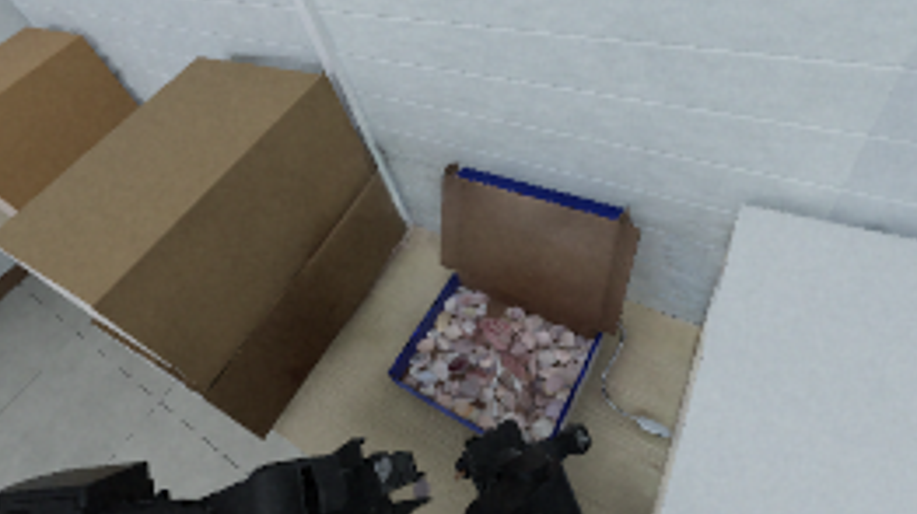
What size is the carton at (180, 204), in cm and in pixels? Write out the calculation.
Actual size ≈ 44.3 cm
Edge pixels: (95, 317), (283, 70)
Size in pixels = √((283 − 95)² + (317 − 70)²) = 310 px
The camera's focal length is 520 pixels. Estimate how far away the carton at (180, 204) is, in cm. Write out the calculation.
Depth = focal length × actual size / size in pixels = 520 × 44.3 / 310 = 74.3 cm
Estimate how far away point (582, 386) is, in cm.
78.7
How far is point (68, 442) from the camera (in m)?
1.83
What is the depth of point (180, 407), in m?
1.81
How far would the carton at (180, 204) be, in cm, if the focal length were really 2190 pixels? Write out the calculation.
Depth = focal length × actual size / size in pixels = 2190 × 44.3 / 310 = 313.0 cm
